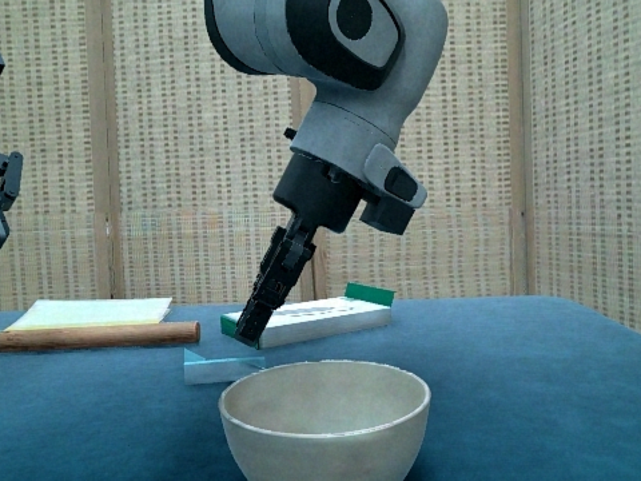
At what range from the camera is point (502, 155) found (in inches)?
49.38

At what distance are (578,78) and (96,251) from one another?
3.752 ft

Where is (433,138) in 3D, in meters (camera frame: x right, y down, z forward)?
(0.263, -0.238, 1.240)

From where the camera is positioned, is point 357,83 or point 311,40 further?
point 357,83

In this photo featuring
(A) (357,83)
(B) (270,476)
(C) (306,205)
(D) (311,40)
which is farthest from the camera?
(C) (306,205)

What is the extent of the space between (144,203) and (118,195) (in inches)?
2.68

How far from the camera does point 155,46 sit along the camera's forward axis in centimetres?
124.7

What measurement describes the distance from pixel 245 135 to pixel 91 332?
27.65 inches

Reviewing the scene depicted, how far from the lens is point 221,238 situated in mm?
1257

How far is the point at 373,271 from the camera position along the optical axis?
1.248m

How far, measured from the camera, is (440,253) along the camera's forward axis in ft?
4.129

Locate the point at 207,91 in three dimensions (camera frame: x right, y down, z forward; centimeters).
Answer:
(-26.2, -34.6, 123.9)

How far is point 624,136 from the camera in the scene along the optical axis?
98.1 cm

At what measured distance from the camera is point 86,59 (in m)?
1.265

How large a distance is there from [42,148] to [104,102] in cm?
18.9

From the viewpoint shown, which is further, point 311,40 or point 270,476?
point 311,40

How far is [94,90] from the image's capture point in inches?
49.88
